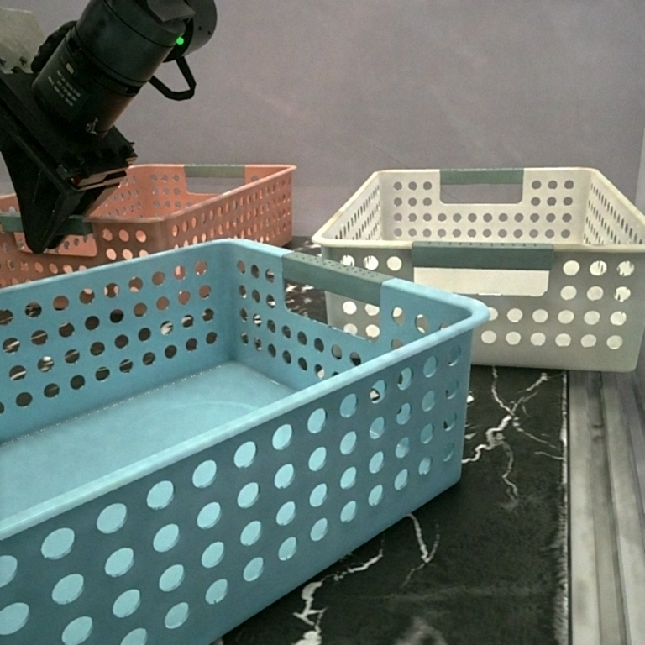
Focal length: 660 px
- Guess how far the blue basket at <187, 554> is from the lens.
- 0.204 metres.
- I want the one farther from the camera, pixel <262, 616> or the white basket at <567, 301>.
- The white basket at <567, 301>.
- Which is the far one, pixel <331, 584> or pixel <516, 347>?
- Pixel <516, 347>.
- Depth check: is pixel <487, 249> in front of pixel <371, 185> from the camera's point of view?
- Yes.
- What's the distance to pixel <503, 291> from the camera position?
- 0.551 metres.
- From where this photo was taken, how far away is pixel <263, 566>?
- 0.230 metres.
